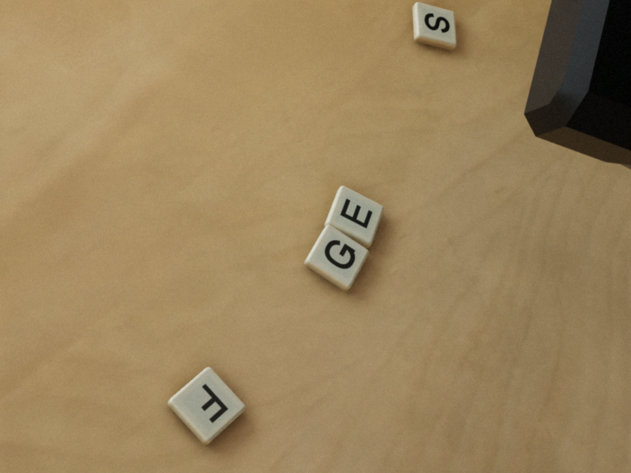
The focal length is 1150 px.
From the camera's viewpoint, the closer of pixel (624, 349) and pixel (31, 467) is pixel (31, 467).
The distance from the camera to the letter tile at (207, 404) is 15 inches.
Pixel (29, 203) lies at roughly 15 inches from the camera.
